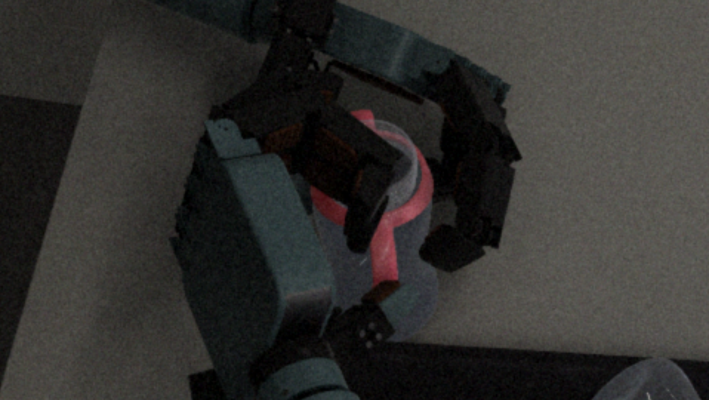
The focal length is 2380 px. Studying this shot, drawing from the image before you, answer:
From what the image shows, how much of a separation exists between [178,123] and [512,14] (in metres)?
0.225

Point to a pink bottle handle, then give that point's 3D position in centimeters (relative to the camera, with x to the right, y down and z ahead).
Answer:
[379,240], at (1.3, 2.2, 126.4)

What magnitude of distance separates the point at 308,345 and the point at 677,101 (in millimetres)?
430

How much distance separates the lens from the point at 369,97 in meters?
1.474

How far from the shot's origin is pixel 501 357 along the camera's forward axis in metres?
1.349

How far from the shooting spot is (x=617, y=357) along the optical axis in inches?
53.10

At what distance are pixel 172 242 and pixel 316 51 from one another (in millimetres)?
182

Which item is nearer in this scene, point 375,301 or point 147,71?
point 375,301

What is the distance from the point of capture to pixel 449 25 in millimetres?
1504

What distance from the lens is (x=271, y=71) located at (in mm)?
1310

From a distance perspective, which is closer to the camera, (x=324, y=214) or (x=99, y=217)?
(x=324, y=214)

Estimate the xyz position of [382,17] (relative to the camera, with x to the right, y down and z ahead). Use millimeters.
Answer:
(18, -116, 1508)

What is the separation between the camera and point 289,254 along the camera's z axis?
1.115m

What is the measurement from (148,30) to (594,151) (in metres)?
0.291

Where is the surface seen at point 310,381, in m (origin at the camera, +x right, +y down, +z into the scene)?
(-0.021, 0.085, 1.115)

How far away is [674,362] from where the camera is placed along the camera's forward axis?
1.347 metres

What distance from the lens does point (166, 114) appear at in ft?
4.810

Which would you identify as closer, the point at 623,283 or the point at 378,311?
the point at 378,311
